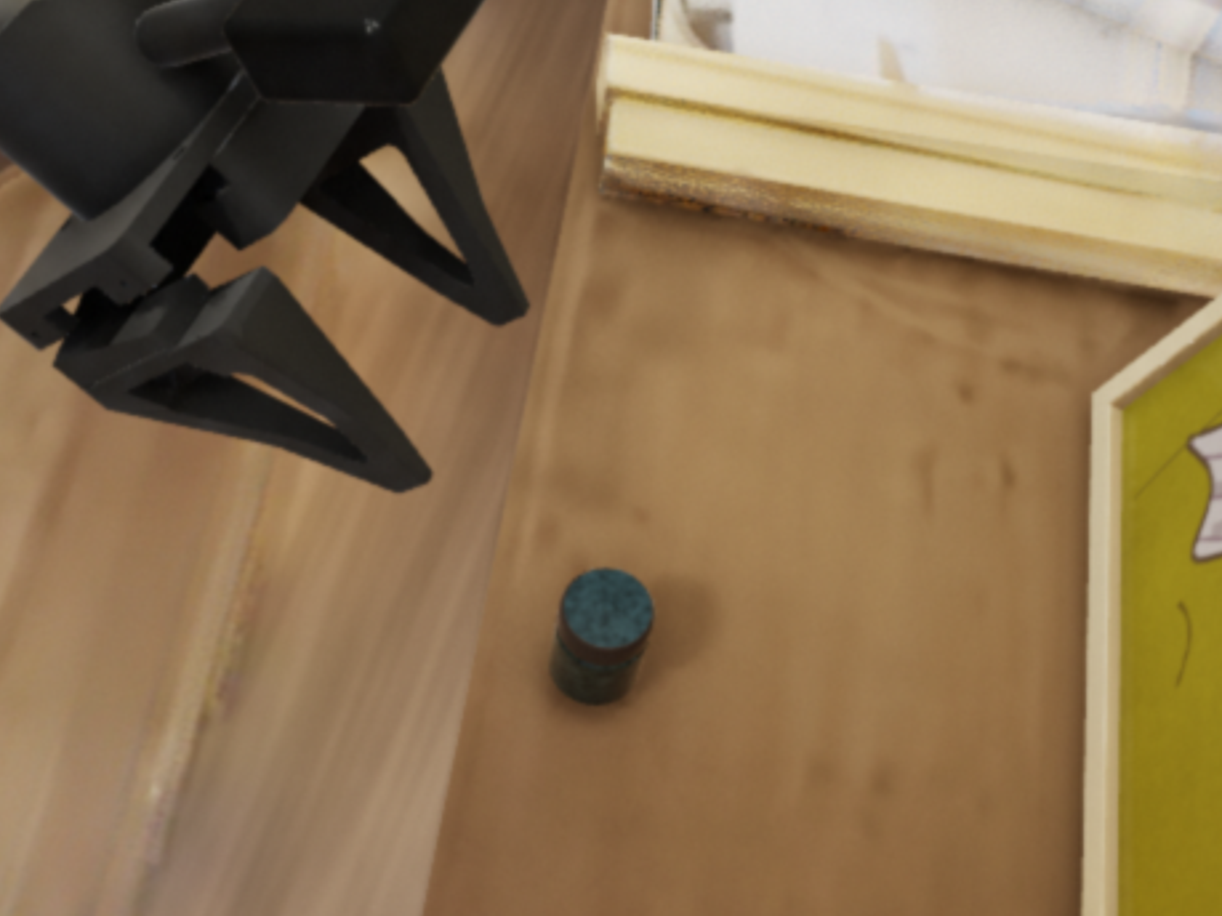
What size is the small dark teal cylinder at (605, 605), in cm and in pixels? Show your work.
True span: about 2.6 cm
Endpoints: (605, 567), (605, 665)
Span in the image = 665 - 567 = 98 px
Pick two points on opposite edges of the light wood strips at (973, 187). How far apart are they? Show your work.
True span: about 5.5 cm
Endpoints: (962, 255), (988, 96)
Span in the image = sqrt((988 - 962)^2 + (255 - 96)^2) = 161 px
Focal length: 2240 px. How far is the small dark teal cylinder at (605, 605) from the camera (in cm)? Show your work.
Distance = focal length * true span / span in the image = 2240 * 2.6 / 98 = 59.4 cm
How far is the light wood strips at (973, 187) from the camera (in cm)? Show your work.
Distance = focal length * true span / span in the image = 2240 * 5.5 / 161 = 76.5 cm
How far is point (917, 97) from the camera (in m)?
0.738
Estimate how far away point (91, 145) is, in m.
0.507
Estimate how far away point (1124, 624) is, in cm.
65.0
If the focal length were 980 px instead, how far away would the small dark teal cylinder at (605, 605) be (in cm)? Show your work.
Distance = focal length * true span / span in the image = 980 * 2.6 / 98 = 26.0 cm
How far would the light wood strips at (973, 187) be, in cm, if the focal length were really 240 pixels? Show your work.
Distance = focal length * true span / span in the image = 240 * 5.5 / 161 = 8.2 cm
